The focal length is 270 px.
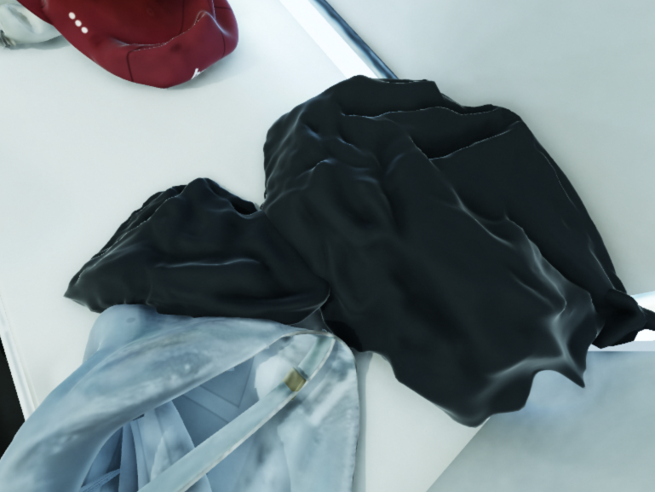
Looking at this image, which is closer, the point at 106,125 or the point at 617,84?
the point at 617,84

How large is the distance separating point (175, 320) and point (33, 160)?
0.23 metres

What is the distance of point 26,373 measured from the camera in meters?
0.19

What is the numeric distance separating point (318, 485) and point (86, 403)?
152 mm

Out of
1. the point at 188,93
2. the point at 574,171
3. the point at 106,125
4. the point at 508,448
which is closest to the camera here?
the point at 508,448

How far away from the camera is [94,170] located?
260 mm

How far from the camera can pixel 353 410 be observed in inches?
8.40

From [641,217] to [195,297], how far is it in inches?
13.20

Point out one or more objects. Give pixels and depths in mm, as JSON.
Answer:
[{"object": "black clothing", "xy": [481, 254], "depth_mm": 190}]

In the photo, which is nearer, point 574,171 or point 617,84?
point 617,84

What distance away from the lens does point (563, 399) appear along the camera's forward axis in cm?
21.0

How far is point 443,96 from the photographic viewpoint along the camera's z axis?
10.61 inches

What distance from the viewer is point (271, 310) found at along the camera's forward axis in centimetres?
19.0

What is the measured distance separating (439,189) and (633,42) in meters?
0.14

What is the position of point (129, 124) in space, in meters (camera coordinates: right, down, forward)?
(-0.216, -0.133, 0.289)

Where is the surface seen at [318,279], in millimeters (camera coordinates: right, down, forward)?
(-8, 26, 214)

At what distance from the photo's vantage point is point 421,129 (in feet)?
0.81

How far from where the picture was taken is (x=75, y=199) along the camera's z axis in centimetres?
24.5
